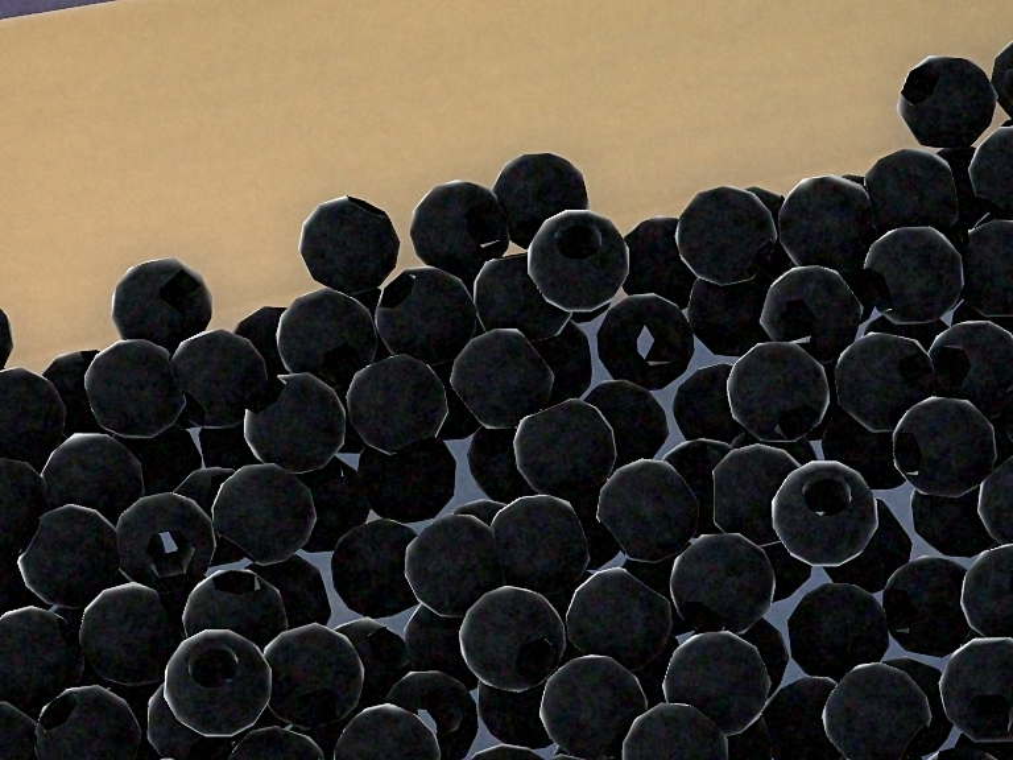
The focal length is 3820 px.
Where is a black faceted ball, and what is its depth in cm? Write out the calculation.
Pixel: (843, 533)
Edges: (795, 469), (854, 558)
Span in the image = √((854 − 795)² + (558 − 469)²) = 107 px
Physical span ≈ 1.4 cm
Depth = focal length × physical span / span in the image = 3820 × 1.4 / 107 = 50.0 cm
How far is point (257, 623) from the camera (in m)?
0.519
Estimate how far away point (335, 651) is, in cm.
51.4
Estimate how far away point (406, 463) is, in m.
0.540
